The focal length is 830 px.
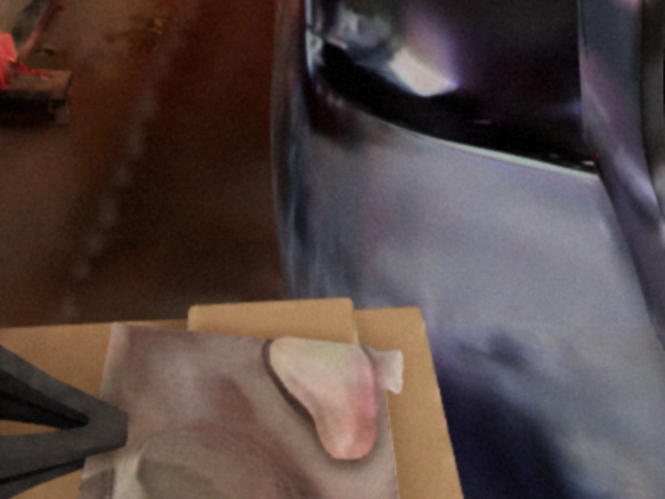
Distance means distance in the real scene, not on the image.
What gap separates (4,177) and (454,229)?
1.606 metres

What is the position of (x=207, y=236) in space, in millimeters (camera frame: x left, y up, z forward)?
(273, 30, 1820)

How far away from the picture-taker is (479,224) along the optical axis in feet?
2.006

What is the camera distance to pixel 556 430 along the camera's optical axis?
26.93 inches

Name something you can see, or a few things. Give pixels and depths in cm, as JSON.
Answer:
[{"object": "thin grey sheet", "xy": [234, 425], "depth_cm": 33.5}, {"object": "pinkish-white blob", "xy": [304, 373], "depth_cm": 35.5}]

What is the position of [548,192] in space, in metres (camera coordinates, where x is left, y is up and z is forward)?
(-0.153, 0.040, 0.584)

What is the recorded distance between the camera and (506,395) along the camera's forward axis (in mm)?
675

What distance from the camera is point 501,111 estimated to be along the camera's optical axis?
2.072 ft

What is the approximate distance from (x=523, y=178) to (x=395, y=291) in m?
0.144

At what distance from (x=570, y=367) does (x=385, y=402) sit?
1.040 feet

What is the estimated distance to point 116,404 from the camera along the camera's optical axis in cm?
33.2

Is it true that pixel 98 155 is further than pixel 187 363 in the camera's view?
Yes

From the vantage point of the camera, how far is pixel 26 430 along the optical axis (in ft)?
1.260

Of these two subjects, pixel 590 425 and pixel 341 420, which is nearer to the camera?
pixel 341 420

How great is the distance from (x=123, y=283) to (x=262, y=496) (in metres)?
1.452

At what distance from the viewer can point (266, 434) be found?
33.5cm

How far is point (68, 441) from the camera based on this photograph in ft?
1.008

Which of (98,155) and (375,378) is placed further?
(98,155)
